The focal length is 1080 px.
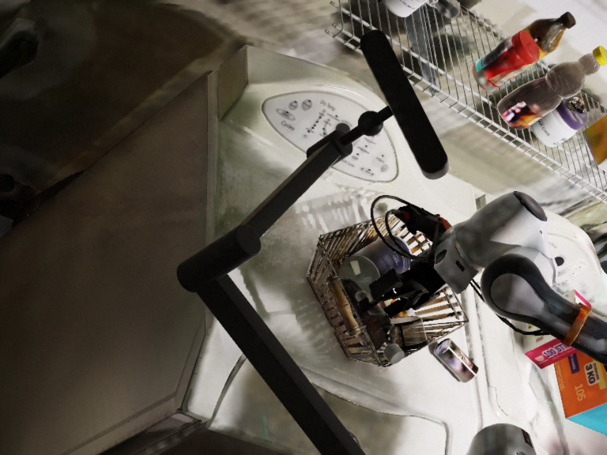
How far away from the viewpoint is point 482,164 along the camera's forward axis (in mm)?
2748

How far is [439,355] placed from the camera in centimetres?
212.1

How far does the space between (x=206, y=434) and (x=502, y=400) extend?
713 millimetres

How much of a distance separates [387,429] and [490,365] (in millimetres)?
360

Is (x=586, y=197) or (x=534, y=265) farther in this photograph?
(x=586, y=197)

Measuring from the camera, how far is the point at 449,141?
104.47 inches

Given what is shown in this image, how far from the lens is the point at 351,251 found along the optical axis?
82.36 inches

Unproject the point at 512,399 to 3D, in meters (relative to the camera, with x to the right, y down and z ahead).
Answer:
(0.434, 0.357, 2.238)

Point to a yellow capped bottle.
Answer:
(565,77)

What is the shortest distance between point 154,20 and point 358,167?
52.4cm

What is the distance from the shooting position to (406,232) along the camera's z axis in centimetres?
212.1

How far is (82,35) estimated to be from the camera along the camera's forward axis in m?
2.244

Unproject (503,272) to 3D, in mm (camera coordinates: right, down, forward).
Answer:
(310, 70, 1665)

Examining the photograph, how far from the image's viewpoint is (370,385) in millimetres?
1949

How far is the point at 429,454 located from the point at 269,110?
0.718 metres

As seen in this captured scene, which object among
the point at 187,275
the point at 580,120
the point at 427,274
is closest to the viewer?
the point at 187,275

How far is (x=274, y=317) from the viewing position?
184.1cm

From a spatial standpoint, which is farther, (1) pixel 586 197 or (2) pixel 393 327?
(1) pixel 586 197

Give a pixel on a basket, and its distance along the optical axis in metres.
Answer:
[345, 308], 1.773 metres

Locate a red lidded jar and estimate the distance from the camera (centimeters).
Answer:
[488,71], 205.1 centimeters
